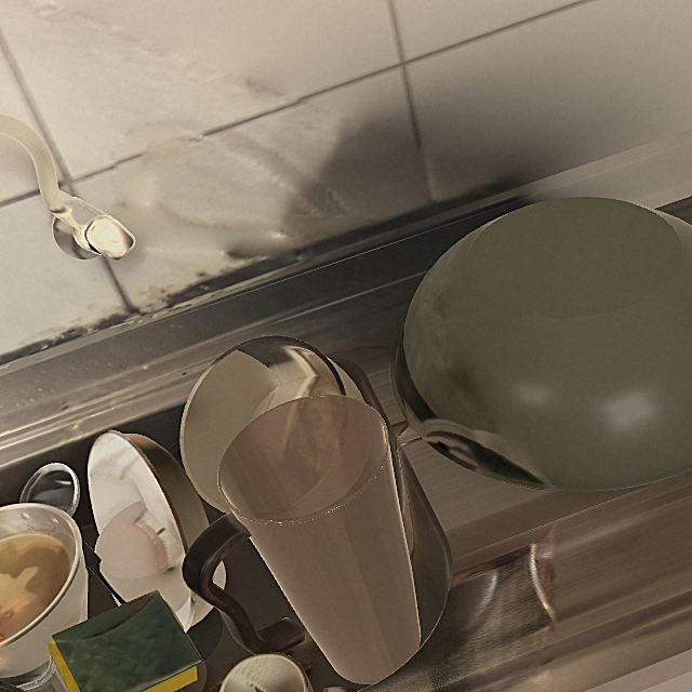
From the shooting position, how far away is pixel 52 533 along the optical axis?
2.772 feet

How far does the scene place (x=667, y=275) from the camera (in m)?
0.775

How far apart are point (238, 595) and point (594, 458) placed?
0.387m

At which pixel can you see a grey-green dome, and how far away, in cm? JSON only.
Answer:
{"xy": [549, 331], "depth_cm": 76.0}

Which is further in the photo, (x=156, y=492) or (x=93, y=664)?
(x=156, y=492)

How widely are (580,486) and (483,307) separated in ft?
0.571

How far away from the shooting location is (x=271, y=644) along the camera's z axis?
0.754 m

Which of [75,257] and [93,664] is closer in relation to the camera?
[93,664]

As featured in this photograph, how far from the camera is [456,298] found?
0.827m

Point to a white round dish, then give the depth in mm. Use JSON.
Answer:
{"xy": [175, 495], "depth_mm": 781}

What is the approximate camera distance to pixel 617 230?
0.838m

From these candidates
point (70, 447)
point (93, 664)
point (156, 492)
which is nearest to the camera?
point (93, 664)

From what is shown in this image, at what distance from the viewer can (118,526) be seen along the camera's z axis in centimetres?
89.7

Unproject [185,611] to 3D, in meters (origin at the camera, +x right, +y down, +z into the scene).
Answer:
(-0.154, 0.254, 0.865)

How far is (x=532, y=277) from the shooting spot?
2.654 ft

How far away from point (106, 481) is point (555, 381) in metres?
0.465

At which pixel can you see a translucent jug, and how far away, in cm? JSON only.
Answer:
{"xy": [321, 539], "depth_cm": 65.9}

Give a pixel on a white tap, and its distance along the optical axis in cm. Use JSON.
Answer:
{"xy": [88, 238], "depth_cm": 82.6}

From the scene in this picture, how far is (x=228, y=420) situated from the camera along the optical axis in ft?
3.092

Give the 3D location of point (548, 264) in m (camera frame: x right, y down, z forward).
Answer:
(0.184, -0.074, 0.819)

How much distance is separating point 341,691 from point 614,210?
0.504 m
